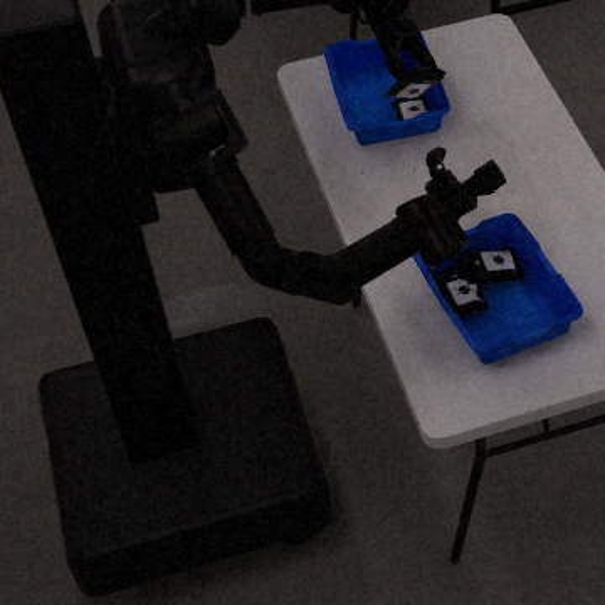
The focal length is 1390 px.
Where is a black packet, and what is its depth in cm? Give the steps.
Position in the image: (424, 74)
Edge pixels: (393, 97), (436, 67)
Apparent size = √((436 − 393)² + (97 − 67)²) = 52 px
Real size ≈ 11.8 cm
Distance from the camera = focal length × real size / apparent size = 1390 × 11.8 / 52 = 315.4 cm
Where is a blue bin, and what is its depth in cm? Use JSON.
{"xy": [541, 293], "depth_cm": 283.2}
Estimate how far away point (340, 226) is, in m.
2.99
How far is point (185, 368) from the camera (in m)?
3.36
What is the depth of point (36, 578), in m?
3.29
